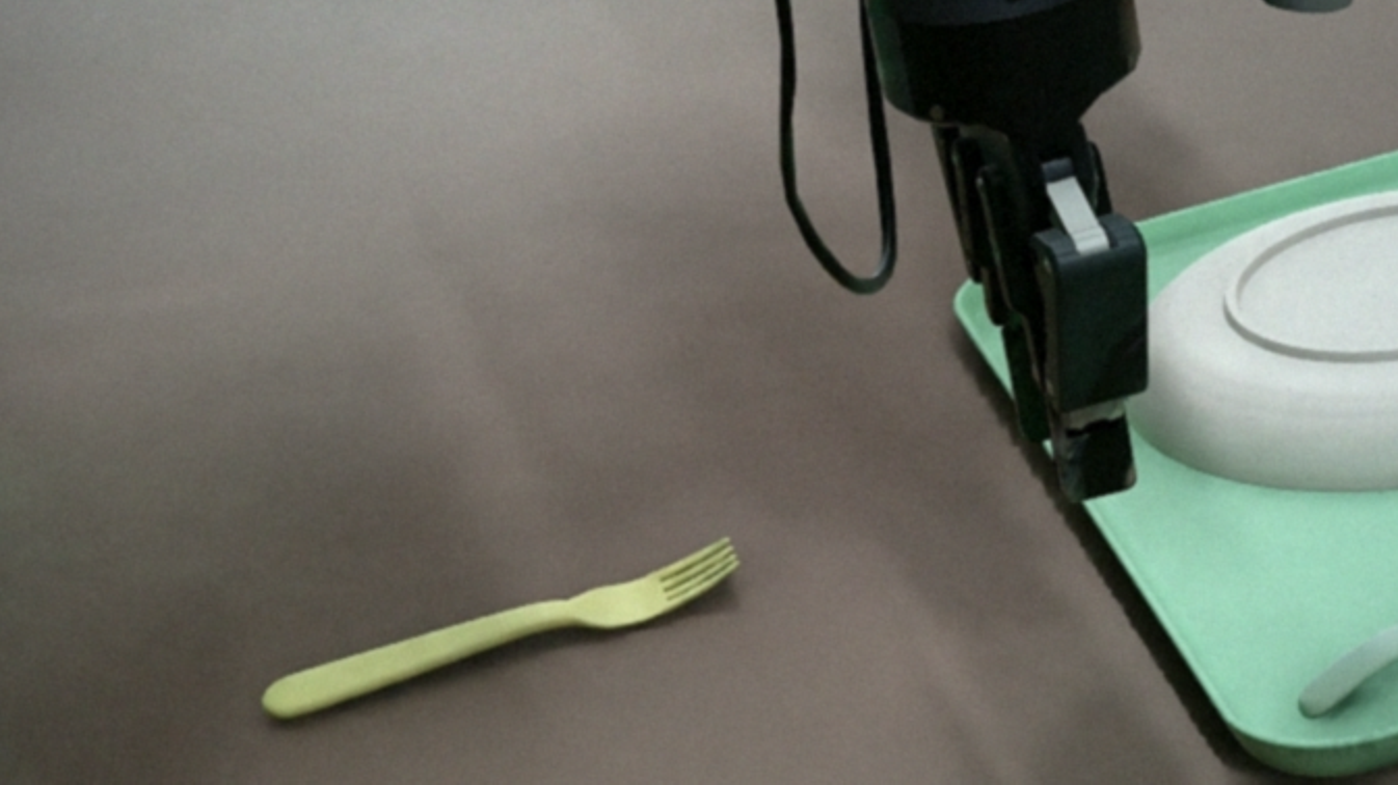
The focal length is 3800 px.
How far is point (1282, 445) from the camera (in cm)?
122.2
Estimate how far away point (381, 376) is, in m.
1.458
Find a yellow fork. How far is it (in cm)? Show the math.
Position in the image: (428, 648)
Edges: (266, 711), (739, 562)
Size in pixels = √((739 − 266)² + (711 − 562)²) = 496 px
True size ≈ 16.0 cm
Distance = focal length × true size / size in pixels = 3800 × 16.0 / 496 = 122.6 cm
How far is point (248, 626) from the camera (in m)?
1.293
